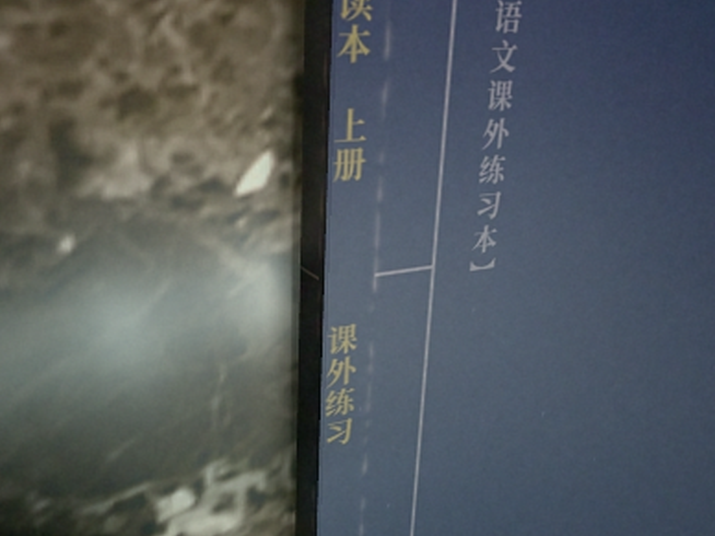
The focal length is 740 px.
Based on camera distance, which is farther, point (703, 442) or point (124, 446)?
point (703, 442)

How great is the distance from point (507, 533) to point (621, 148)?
68 mm

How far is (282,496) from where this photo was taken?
11.7 centimetres

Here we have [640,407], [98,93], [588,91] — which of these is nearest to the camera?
[98,93]

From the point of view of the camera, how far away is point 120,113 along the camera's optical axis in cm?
8.7

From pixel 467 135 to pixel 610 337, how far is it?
0.049m

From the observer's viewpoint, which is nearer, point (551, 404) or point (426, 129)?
point (426, 129)

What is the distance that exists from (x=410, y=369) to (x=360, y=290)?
0.017 m

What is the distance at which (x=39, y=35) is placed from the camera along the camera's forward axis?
7.9cm

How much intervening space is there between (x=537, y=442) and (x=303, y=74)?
0.074m

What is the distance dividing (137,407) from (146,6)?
0.170 feet

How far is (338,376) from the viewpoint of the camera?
0.347 feet

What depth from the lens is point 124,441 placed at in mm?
99

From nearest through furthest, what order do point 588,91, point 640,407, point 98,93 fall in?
point 98,93, point 588,91, point 640,407

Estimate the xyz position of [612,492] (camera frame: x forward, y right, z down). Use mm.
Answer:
(145, 47, 42)

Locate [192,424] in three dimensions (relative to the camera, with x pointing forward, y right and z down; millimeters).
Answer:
(104, -24, 22)

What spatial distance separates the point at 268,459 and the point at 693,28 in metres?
0.092

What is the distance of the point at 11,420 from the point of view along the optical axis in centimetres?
8.9

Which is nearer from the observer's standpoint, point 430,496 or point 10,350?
point 10,350

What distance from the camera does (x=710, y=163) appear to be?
13.0 centimetres

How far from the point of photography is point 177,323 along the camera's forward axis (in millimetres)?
99

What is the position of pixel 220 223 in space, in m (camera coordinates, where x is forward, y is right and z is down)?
(0.098, -0.018, -0.006)

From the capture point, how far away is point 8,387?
88mm
